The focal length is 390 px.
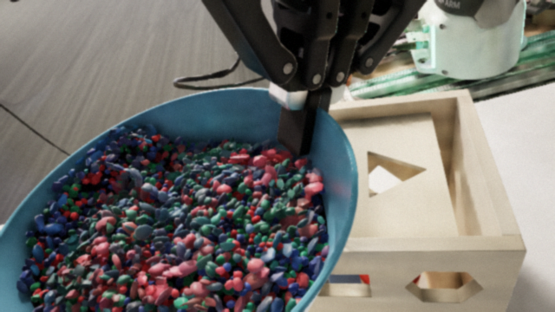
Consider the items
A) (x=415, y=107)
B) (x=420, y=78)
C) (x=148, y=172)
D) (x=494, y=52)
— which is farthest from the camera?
(x=420, y=78)

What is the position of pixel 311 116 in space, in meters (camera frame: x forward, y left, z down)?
(0.196, -0.017, -0.020)

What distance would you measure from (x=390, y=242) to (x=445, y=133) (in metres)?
0.138

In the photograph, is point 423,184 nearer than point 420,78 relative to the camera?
Yes

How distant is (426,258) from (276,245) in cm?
9.2

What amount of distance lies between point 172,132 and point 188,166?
0.034m

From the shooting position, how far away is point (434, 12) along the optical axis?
633 millimetres

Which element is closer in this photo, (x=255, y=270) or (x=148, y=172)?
(x=255, y=270)

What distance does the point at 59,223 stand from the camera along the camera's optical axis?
0.675 feet

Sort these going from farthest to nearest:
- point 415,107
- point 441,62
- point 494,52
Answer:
point 441,62 → point 494,52 → point 415,107

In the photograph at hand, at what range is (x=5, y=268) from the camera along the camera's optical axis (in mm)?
181

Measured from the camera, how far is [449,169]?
339 mm

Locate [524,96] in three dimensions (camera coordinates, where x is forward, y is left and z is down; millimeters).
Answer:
(470, -299, -72)

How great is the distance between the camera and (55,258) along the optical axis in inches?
7.59

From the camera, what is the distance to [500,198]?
0.218m

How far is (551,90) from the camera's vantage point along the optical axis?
0.466 m

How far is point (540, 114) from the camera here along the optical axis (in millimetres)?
442

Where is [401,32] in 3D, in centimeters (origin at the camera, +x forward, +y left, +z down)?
(20.0, -6.4, -6.4)

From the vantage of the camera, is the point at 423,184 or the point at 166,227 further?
the point at 423,184

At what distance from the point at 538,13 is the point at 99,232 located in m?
0.851

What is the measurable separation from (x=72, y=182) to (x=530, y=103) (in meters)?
0.486

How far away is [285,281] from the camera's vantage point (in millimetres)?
162

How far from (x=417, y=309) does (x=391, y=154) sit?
10.5cm
